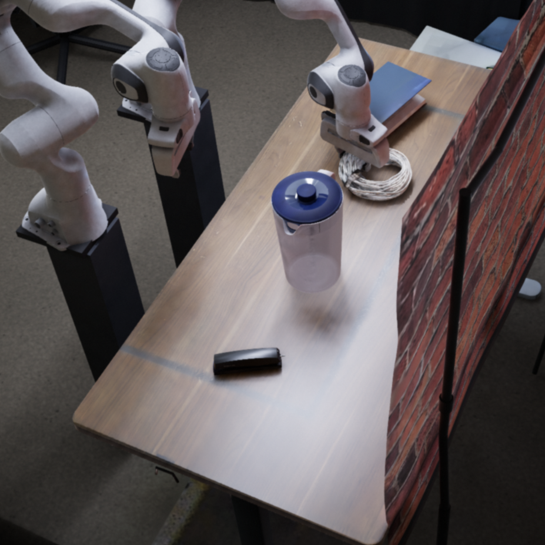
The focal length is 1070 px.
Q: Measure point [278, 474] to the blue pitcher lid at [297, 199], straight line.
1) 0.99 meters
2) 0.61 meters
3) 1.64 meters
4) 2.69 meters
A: 2
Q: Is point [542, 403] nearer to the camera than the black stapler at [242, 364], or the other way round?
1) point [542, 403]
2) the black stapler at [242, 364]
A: 2
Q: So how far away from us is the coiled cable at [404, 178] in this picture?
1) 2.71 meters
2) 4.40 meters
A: 1
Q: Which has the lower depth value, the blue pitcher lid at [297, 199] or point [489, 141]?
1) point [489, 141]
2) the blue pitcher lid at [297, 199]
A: 1
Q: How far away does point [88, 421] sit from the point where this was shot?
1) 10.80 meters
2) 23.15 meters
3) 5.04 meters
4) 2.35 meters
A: 4
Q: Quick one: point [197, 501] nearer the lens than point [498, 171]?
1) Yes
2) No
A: 2
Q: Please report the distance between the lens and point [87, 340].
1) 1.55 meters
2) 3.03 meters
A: 2
